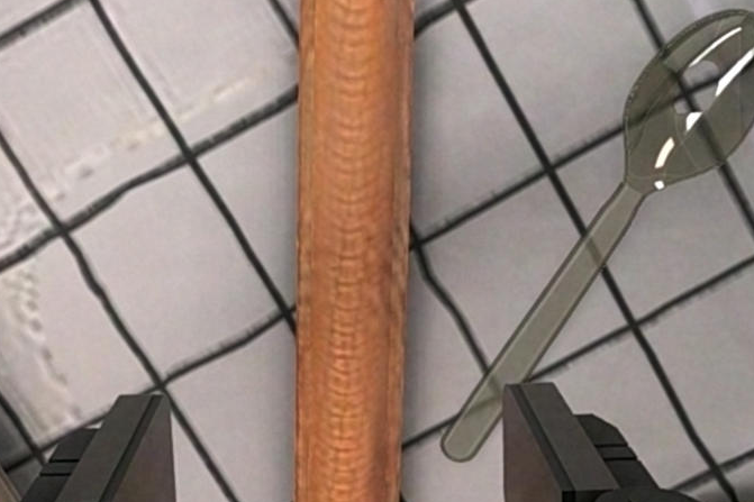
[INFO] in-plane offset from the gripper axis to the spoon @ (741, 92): 0.099 meters right, then 0.045 meters up.
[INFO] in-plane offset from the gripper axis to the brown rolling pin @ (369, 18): 0.007 meters right, then 0.063 meters up.
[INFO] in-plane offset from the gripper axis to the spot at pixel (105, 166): 0.058 meters left, then 0.026 meters up.
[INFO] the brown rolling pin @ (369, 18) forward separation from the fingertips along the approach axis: 0.088 meters.
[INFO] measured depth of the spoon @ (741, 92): 0.250 meters.
